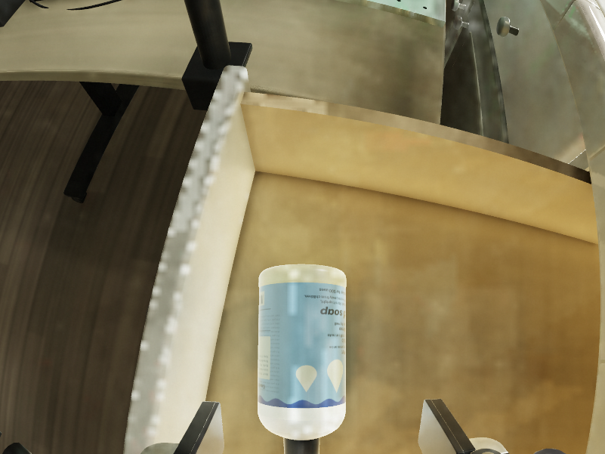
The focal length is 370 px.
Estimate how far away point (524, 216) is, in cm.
32.4
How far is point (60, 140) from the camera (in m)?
1.202
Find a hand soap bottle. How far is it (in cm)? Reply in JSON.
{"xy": [312, 316], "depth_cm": 25.1}
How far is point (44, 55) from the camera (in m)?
0.408
